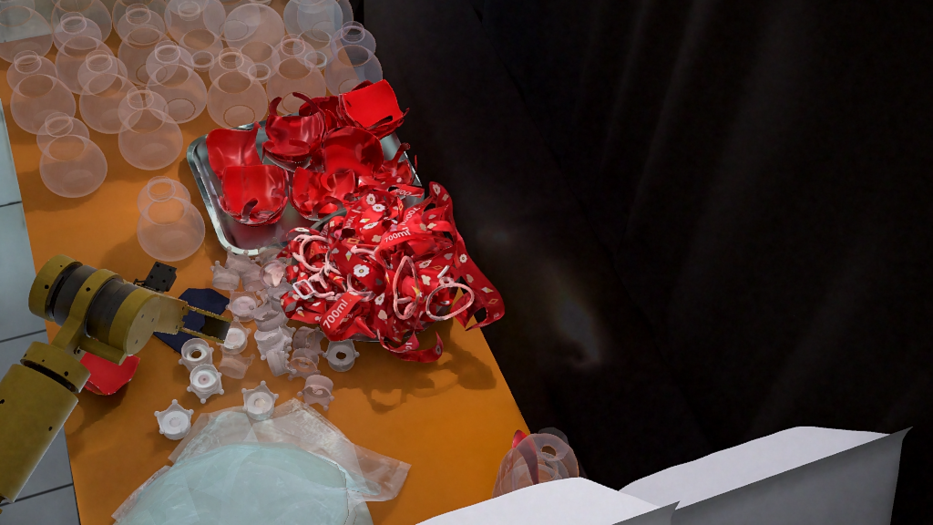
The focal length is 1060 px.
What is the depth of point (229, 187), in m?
1.651
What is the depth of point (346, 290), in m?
1.509
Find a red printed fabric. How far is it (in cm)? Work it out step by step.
Pixel: (328, 323)
Edges: (281, 306), (336, 272)
Span in the image = √((336 − 281)² + (306 − 272)²) = 65 px
Real span ≈ 9.2 cm
Depth = focal length × real span ÷ span in the image = 1060 × 9.2 ÷ 65 = 150.0 cm
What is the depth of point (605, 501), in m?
0.970
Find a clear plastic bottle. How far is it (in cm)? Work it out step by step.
Pixel: (169, 205)
Edges: (138, 218), (203, 218)
Span in the image = 203 − 138 = 65 px
Real span ≈ 9.4 cm
Depth = focal length × real span ÷ span in the image = 1060 × 9.4 ÷ 65 = 153.3 cm
